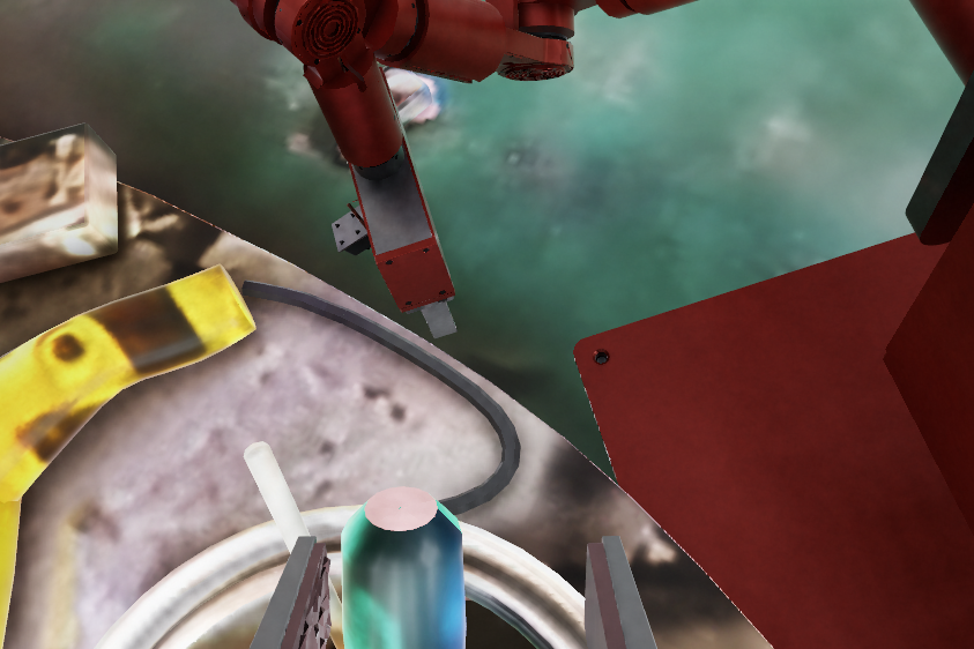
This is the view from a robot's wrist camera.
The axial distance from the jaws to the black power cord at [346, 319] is 9.7 inches.
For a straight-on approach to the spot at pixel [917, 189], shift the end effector 8.0 inches right and 1.2 inches up.
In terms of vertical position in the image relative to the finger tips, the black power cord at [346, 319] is further up.
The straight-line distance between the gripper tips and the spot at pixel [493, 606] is 1.7 inches.
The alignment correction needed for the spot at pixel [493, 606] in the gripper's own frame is 0.3 inches right and 1.1 inches down.
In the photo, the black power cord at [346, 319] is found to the left of the gripper.
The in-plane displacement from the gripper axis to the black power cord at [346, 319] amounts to 2.3 inches left and 1.0 inches down.
